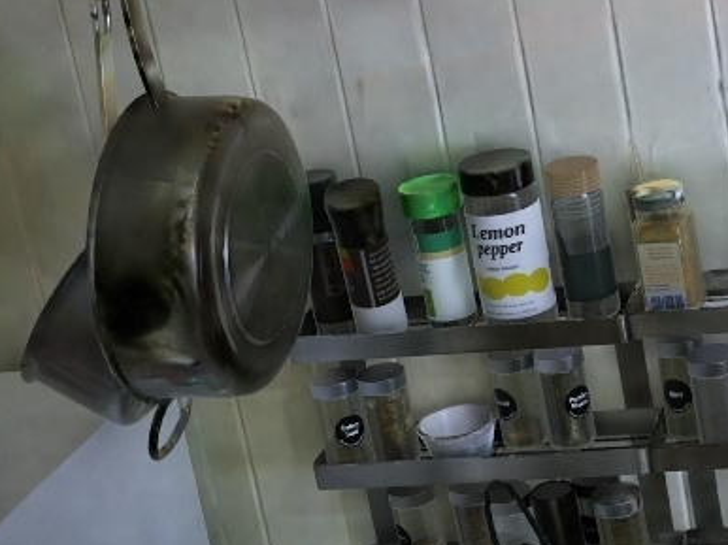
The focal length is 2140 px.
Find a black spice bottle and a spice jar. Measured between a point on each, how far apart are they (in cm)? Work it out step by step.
Black spice bottle: at (383, 287), depth ≈ 186.0 cm
Spice jar: at (717, 363), depth ≈ 180.7 cm
Gap in the image plane ≈ 29.3 cm
Depth gap = 186.0 - 180.7 = 5.3 cm
Distance = √(gap in the image plane² + depth gap²) = √(29.3² + 5.3²) = 29.8 cm
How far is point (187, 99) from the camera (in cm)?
165.4
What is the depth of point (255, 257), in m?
1.65
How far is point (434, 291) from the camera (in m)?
1.88
